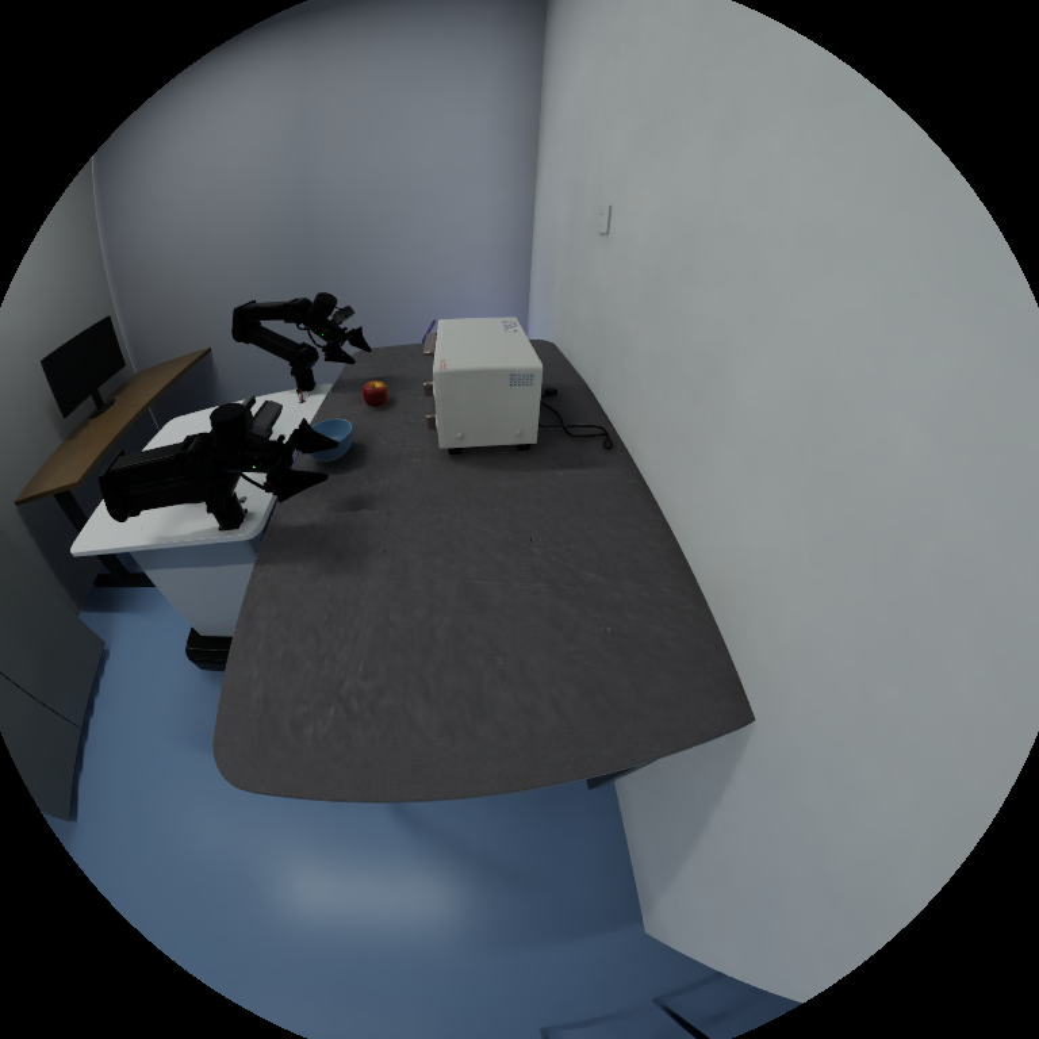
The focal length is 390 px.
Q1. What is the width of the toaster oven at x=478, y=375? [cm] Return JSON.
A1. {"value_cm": 22.2}

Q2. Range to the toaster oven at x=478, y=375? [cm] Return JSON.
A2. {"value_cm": 66.6}

